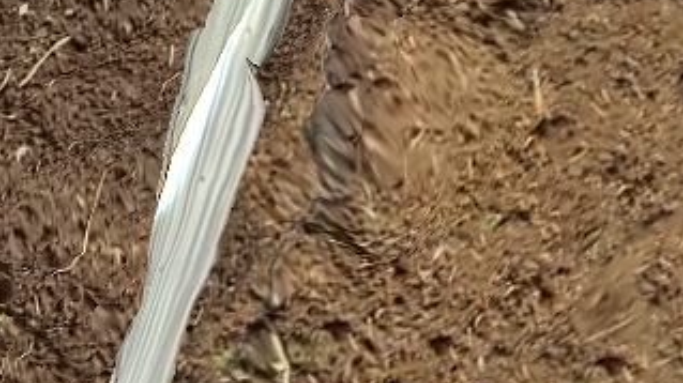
Q1. Can you tell how far the point at (300, 116) is from the camera? Roughly is fine. Reply in plain English.
A1. 49 inches.

Q2. Distance of the point at (641, 240) from the lens? Roughly is fine. Reply in plain English.
A2. It's roughly 45 inches from the lens.

Q3. distance from the point at (514, 142) to the point at (300, 116)? Roughly is fine. Reply in plain English.
A3. About 4 inches.

Q4. i need the depth for the point at (514, 142)
Roughly is fine. Reply in plain English.
A4. The camera is 47 inches from the point at (514, 142).

Q5. Work out how far the point at (581, 155) is from the camera's viewpoint. Roughly is fine. Reply in plain English.
A5. Somewhere near 46 inches.

